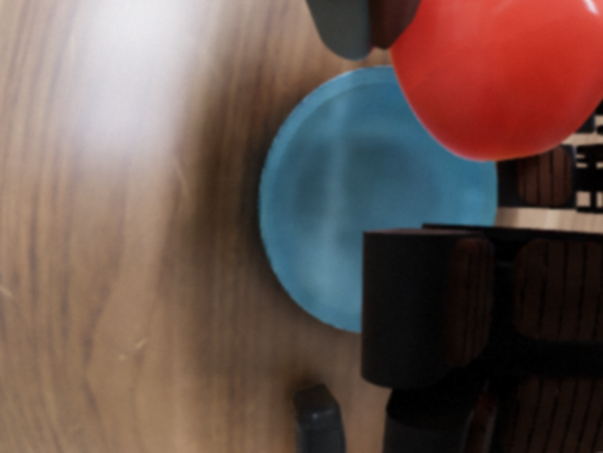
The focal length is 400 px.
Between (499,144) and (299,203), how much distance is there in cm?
7.4

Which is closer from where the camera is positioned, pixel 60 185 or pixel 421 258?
pixel 421 258

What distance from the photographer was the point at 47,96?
0.111 meters

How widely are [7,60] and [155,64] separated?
53mm

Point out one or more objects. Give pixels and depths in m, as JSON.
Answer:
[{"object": "black hand grip exerciser", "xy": [314, 417], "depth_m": 0.135}, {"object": "red apple", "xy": [511, 19], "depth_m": 0.065}]

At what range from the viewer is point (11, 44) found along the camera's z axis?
103 millimetres

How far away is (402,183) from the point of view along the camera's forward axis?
0.150 meters

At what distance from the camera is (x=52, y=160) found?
11.5 cm

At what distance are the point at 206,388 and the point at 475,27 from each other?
0.145 metres

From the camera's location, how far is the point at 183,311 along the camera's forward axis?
0.137 meters

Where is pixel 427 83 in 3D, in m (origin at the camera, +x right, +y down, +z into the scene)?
(0.026, -0.032, 0.082)

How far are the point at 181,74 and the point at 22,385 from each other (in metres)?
0.126

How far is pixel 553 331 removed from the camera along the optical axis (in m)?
0.058

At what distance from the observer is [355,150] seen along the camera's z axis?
14.2 cm

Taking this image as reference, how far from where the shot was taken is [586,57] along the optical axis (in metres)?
0.062

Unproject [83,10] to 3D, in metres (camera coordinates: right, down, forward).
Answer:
(-0.073, -0.073, 0.109)

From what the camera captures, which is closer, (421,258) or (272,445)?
(421,258)

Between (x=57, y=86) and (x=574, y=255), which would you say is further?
(x=57, y=86)
